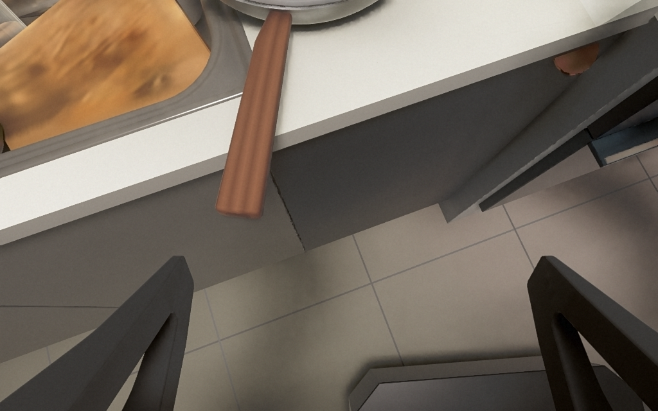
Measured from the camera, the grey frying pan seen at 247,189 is 0.260 m away.
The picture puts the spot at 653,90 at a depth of 0.475 m.
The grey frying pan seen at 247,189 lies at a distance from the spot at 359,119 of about 0.156 m.
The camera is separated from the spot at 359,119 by 0.376 m.
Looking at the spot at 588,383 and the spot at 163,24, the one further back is the spot at 163,24.
